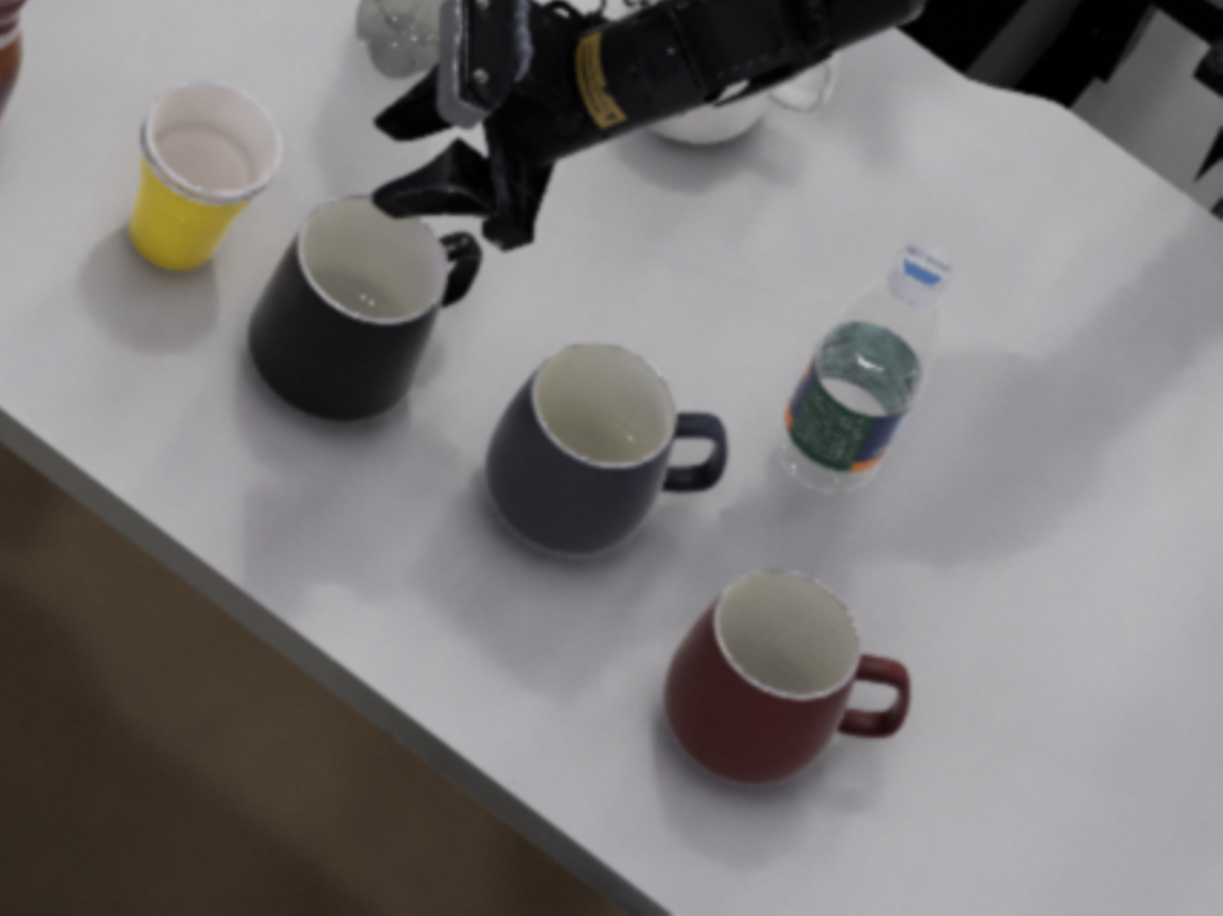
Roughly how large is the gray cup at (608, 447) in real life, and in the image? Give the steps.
True size ≈ 11.1 cm
Edges: (530, 542), (665, 379)
Size in pixels = √((665 − 530)² + (542 − 379)²) = 212 px
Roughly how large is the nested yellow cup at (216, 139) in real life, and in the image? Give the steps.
True size ≈ 7.2 cm
Edges: (147, 139), (280, 139)
Size in pixels = 280 − 147 = 133 px
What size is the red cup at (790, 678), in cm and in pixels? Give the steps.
True size ≈ 11.0 cm
Edges: (697, 764), (854, 620)
Size in pixels = √((854 − 697)² + (764 − 620)²) = 213 px
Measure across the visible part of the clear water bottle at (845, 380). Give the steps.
True size ≈ 5.8 cm
Edges: (809, 360), (906, 415)
Size in pixels = √((906 − 809)² + (415 − 360)²) = 112 px
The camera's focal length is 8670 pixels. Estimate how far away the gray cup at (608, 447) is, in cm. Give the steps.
Distance from the camera = focal length × true size / size in pixels = 8670 × 11.1 / 212 = 453.9 cm
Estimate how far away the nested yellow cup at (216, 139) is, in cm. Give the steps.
Distance from the camera = focal length × true size / size in pixels = 8670 × 7.2 / 133 = 469.4 cm
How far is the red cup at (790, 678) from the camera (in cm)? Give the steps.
Distance from the camera = focal length × true size / size in pixels = 8670 × 11.0 / 213 = 447.7 cm
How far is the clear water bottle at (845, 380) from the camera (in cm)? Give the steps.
Distance from the camera = focal length × true size / size in pixels = 8670 × 5.8 / 112 = 449.0 cm
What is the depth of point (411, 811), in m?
5.28
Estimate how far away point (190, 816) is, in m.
5.24
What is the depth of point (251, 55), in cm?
468.9
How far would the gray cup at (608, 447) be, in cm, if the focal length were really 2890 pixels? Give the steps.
Distance from the camera = focal length × true size / size in pixels = 2890 × 11.1 / 212 = 151.3 cm
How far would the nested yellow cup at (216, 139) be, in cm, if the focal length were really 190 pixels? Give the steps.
Distance from the camera = focal length × true size / size in pixels = 190 × 7.2 / 133 = 10.3 cm
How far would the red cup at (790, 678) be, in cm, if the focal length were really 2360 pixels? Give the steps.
Distance from the camera = focal length × true size / size in pixels = 2360 × 11.0 / 213 = 121.9 cm
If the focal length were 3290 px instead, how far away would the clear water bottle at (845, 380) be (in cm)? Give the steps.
Distance from the camera = focal length × true size / size in pixels = 3290 × 5.8 / 112 = 170.4 cm
